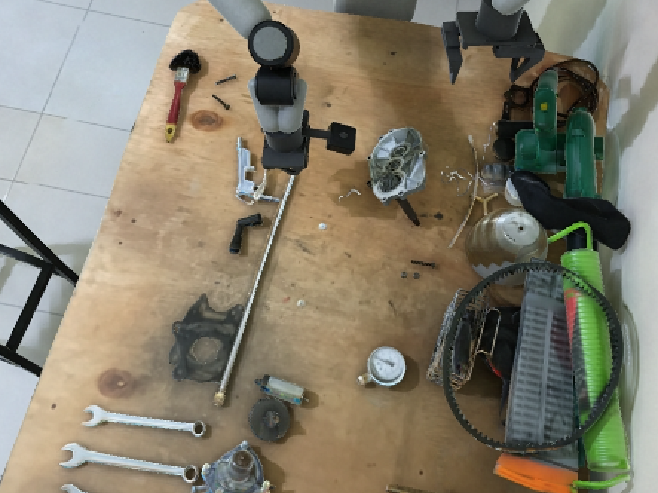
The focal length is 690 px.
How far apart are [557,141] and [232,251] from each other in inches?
23.21

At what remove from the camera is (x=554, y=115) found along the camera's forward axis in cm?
110.8

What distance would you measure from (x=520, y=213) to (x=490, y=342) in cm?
22.0

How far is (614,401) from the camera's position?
95.9cm

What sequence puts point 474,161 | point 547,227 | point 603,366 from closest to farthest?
point 603,366 → point 547,227 → point 474,161

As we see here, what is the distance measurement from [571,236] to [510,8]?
432 mm

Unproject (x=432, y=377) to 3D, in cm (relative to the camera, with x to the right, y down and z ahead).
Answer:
(16.4, 20.6, 109.4)

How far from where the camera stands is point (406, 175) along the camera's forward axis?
114.1 cm

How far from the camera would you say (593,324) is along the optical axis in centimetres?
100.0

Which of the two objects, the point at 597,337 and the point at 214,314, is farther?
the point at 214,314

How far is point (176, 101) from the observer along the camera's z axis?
126.6 centimetres

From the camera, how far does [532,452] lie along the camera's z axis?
3.165 ft

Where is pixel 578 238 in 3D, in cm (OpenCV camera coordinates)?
(41.1, -1.3, 111.9)

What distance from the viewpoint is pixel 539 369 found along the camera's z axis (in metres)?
1.024

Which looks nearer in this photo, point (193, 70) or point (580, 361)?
point (580, 361)

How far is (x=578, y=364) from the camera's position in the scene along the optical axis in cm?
99.3

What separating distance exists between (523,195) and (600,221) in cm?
13.2
